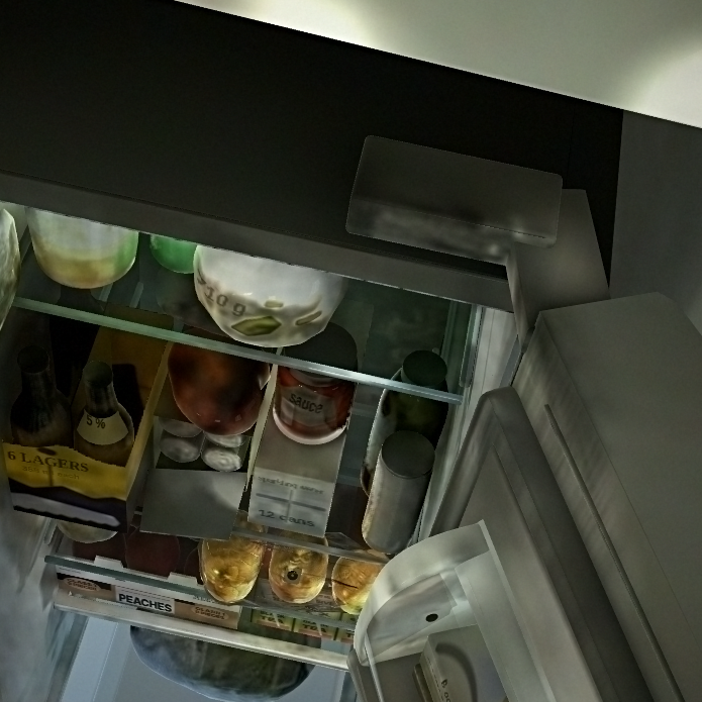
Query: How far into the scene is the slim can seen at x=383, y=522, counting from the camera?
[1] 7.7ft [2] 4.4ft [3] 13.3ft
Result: 2
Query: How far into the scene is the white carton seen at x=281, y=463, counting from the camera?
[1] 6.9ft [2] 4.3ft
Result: 2
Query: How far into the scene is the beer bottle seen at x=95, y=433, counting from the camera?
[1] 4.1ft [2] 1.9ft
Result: 1
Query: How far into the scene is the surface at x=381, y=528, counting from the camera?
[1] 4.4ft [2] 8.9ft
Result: 1
